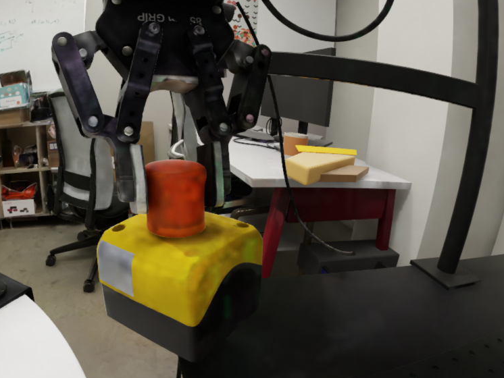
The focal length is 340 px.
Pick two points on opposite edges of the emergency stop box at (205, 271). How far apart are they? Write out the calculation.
True size: about 10.4 cm
Endpoints: (123, 220), (259, 305)
Size in the image = sqrt((259 - 123)^2 + (305 - 220)^2) = 160 px
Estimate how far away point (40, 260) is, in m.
1.920
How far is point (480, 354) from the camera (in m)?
0.205
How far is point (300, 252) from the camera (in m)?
1.338
